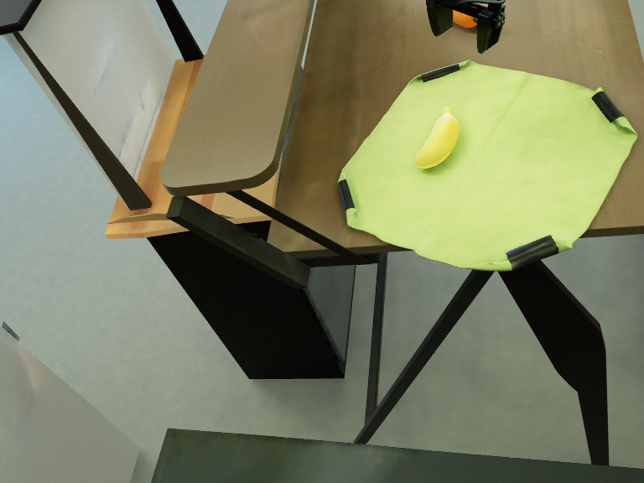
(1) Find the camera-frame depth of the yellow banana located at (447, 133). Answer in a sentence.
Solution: The camera sees the yellow banana located at (447, 133) at a depth of 81cm.
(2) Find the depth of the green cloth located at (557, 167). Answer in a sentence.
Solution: The camera sees the green cloth located at (557, 167) at a depth of 77cm.
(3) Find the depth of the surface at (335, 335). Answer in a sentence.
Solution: The camera sees the surface at (335, 335) at a depth of 141cm.
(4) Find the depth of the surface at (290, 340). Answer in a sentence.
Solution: The camera sees the surface at (290, 340) at a depth of 139cm.
